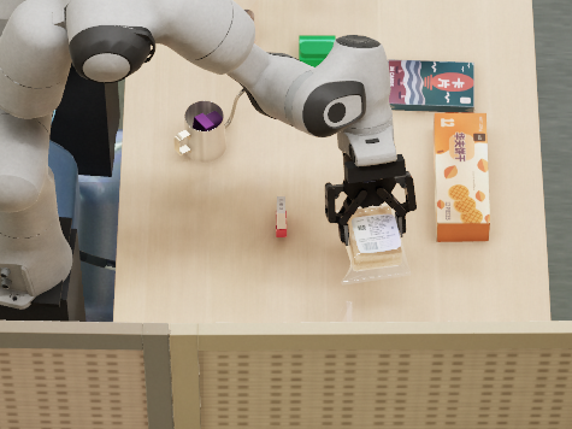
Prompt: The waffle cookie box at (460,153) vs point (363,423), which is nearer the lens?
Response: Point (363,423).

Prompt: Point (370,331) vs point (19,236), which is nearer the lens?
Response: Point (370,331).

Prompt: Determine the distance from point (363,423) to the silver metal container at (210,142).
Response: 1.24 meters.

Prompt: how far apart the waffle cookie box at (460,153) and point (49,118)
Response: 0.73 meters.

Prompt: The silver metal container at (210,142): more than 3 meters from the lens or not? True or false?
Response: True.

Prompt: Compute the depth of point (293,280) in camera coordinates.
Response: 4.54 meters.

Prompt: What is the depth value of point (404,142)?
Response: 4.70 meters.

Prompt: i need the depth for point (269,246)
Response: 4.58 meters.

